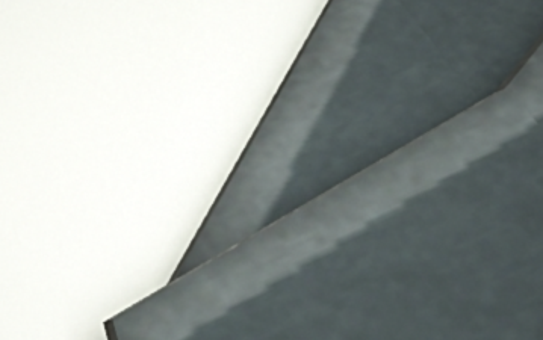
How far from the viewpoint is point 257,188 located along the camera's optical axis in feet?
0.424

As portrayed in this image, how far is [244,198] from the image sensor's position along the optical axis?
12.8 cm

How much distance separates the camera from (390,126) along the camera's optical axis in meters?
0.137

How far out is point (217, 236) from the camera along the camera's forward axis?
0.125 m

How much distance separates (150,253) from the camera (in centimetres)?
12.8

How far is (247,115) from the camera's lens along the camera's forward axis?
0.143 m

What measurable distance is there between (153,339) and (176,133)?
3.9 centimetres

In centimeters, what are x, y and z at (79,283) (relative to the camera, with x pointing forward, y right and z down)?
(12.5, -2.6, 1.6)

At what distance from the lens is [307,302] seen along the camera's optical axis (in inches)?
4.52

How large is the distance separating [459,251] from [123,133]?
0.053 metres

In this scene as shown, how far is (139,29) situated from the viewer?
0.152 m

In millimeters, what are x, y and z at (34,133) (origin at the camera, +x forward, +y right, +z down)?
(139, -36, -6)

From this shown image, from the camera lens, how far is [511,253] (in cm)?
12.1

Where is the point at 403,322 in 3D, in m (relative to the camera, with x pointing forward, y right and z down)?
(0.114, 0.016, 0.019)
